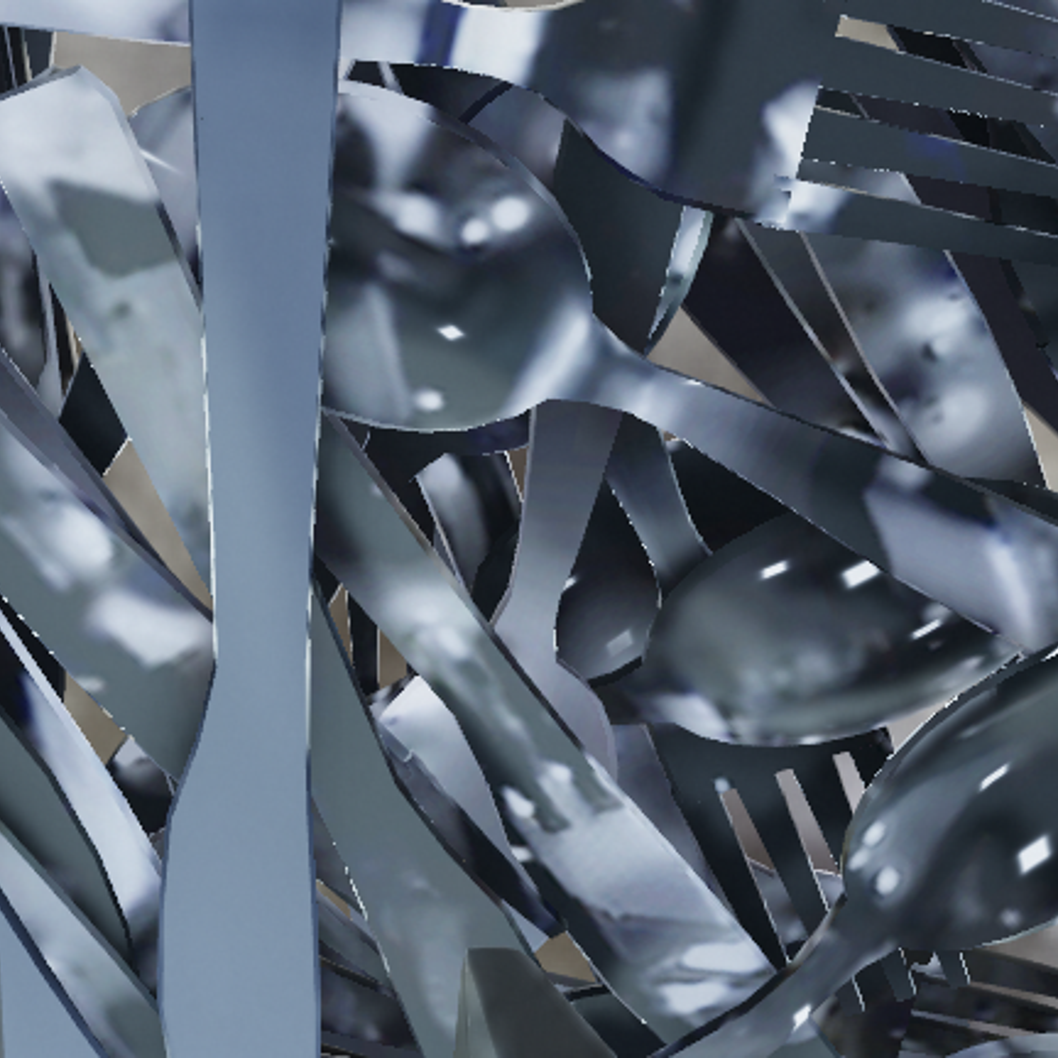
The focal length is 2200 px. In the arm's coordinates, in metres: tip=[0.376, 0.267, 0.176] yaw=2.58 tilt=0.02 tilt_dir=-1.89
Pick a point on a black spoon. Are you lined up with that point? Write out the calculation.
Black spoon: at (924, 865)
Going straight down, the gripper lands at: (249, 279)
Error right in the image ≈ 0.077 m
Error up in the image ≈ -0.071 m
Image right, in the arm's axes = (cos(yaw), sin(yaw)) = (cos(2.58), sin(2.58)) = (-0.846, 0.533)
Image up, in the arm's axes = (-sin(yaw), cos(yaw)) = (-0.533, -0.846)
Move = error right × image right + error up × image up = 0.077 × (-0.846, 0.533) + (-0.071) × (-0.533, -0.846) = (-0.027, 0.101) m
Target = tip + move = (0.376, 0.267) + (-0.027, 0.101) = (0.349, 0.368) m
Length of the move = √((-0.027)² + 0.101²) = 0.105 m
Lined up (within 0.02 m)? 0.105 ≥ 0.02, so no
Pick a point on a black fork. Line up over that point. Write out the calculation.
Black fork: at (682, 104)
Going straight down, the gripper lands at: (249, 279)
Error right in the image ≈ 0.041 m
Error up in the image ≈ 0.013 m
Image right, in the arm's axes = (cos(yaw), sin(yaw)) = (cos(2.58), sin(2.58)) = (-0.846, 0.533)
Image up, in the arm's axes = (-sin(yaw), cos(yaw)) = (-0.533, -0.846)
Move = error right × image right + error up × image up = 0.041 × (-0.846, 0.533) + 0.013 × (-0.533, -0.846) = (-0.042, 0.011) m
Target = tip + move = (0.376, 0.267) + (-0.042, 0.011) = (0.334, 0.278) m
Length of the move = √((-0.042)² + 0.011²) = 0.043 m
Already lined up (within 0.02 m)? 0.043 ≥ 0.02, so no
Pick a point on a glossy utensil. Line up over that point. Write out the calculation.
Glossy utensil: at (576, 804)
Going straight down, the gripper lands at: (249, 279)
Error right in the image ≈ 0.039 m
Error up in the image ≈ -0.069 m
Image right, in the arm's axes = (cos(yaw), sin(yaw)) = (cos(2.58), sin(2.58)) = (-0.846, 0.533)
Image up, in the arm's axes = (-sin(yaw), cos(yaw)) = (-0.533, -0.846)
Move = error right × image right + error up × image up = 0.039 × (-0.846, 0.533) + (-0.069) × (-0.533, -0.846) = (0.004, 0.079) m
Target = tip + move = (0.376, 0.267) + (0.004, 0.079) = (0.380, 0.346) m
Length of the move = √(0.004² + 0.079²) = 0.079 m
Already lined up (within 0.02 m)? 0.079 ≥ 0.02, so no
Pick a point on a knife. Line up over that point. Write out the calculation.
Knife: at (236, 924)
Going straight down, the gripper lands at: (249, 279)
Error right in the image ≈ 0.000 m
Error up in the image ≈ -0.078 m
Image right, in the arm's axes = (cos(yaw), sin(yaw)) = (cos(2.58), sin(2.58)) = (-0.846, 0.533)
Image up, in the arm's axes = (-sin(yaw), cos(yaw)) = (-0.533, -0.846)
Move = error right × image right + error up × image up = 0.000 × (-0.846, 0.533) + (-0.078) × (-0.533, -0.846) = (0.042, 0.066) m
Target = tip + move = (0.376, 0.267) + (0.042, 0.066) = (0.418, 0.333) m
Length of the move = √(0.042² + 0.066²) = 0.078 m
Already lined up (within 0.02 m)? 0.078 ≥ 0.02, so no
